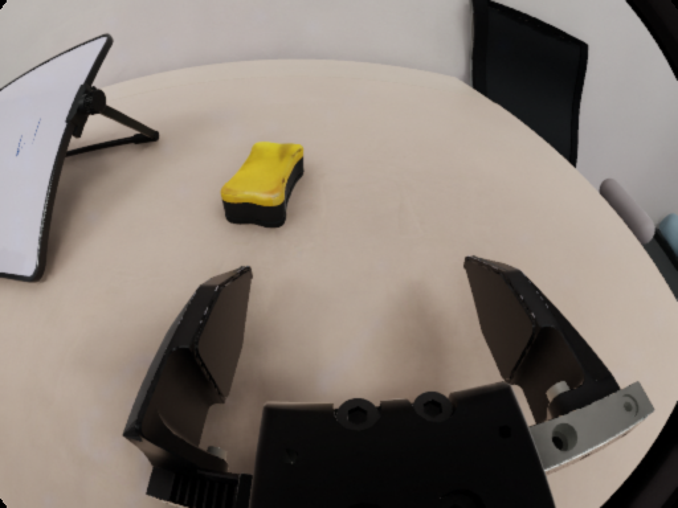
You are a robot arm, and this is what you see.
Operator: Give me the depth of the whiteboard located at (57, 91). Report lengths in cm.
Robot: 12.2
Operator: Say the depth of point (266, 340). Report lengths in cm.
Robot: 11.4
Operator: How far back from the lens is point (256, 114) in cm?
Robot: 28.2
Operator: What's nearer the camera in this picture, point (86, 453) or point (118, 242)?
Robot: point (86, 453)
Operator: I need to know if point (555, 220) is closer than 8.5 centimeters to the camera. True or false?
Robot: false
Operator: Please tell me the depth of point (449, 123) as seen from the camera. Report lengths in cm.
Robot: 31.2
